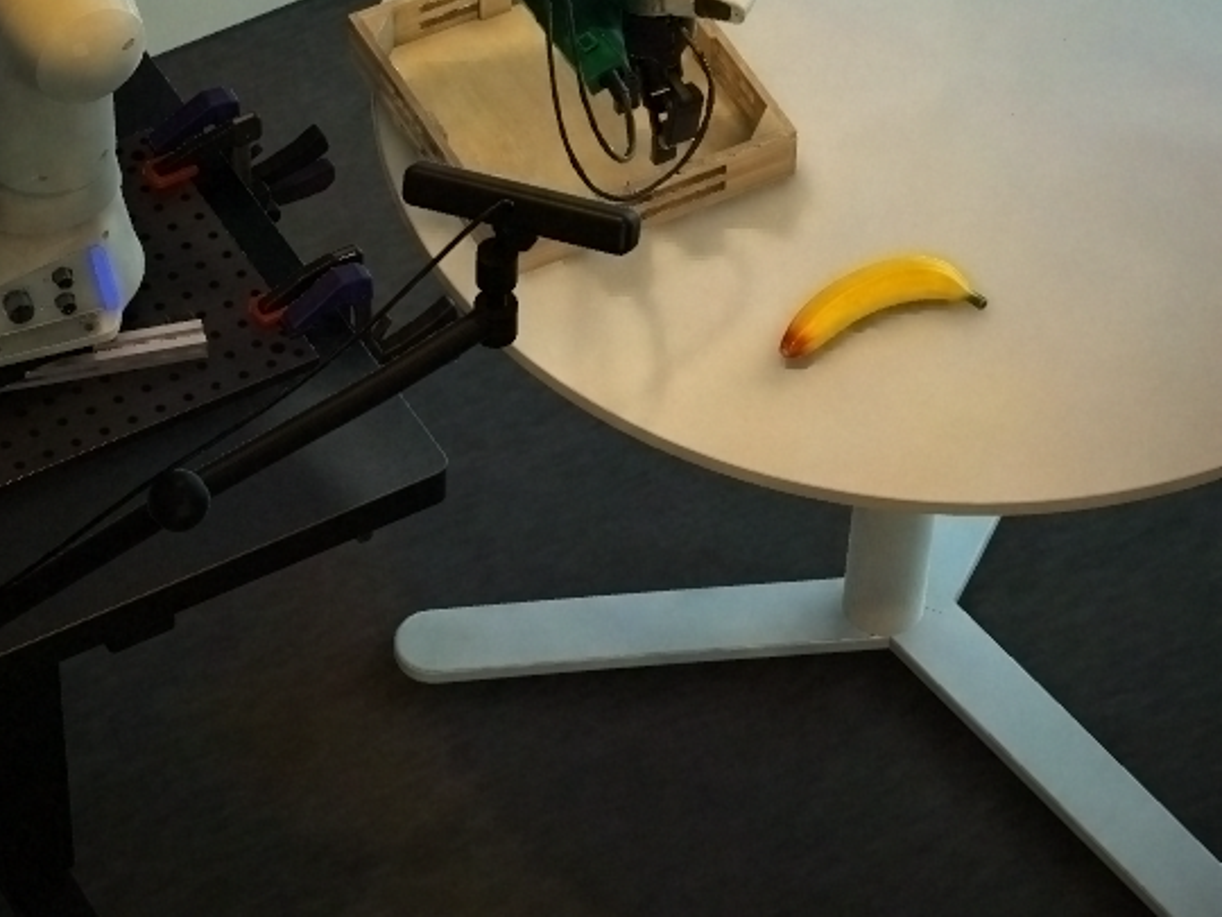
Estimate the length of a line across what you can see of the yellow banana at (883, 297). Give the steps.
Physical size ≈ 15.8 cm
Edge pixels: (789, 322), (963, 277)
Size in pixels = √((963 - 789)² + (322 - 277)²) = 180 px
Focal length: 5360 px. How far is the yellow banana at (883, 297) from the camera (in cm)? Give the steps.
Distance from the camera = focal length · physical size / size in pixels = 5360 · 15.8 / 180 = 470.5 cm
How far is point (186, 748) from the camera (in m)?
5.139
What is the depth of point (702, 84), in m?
4.657
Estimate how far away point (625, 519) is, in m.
5.325
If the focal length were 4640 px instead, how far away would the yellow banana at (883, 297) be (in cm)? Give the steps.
Distance from the camera = focal length · physical size / size in pixels = 4640 · 15.8 / 180 = 407.3 cm
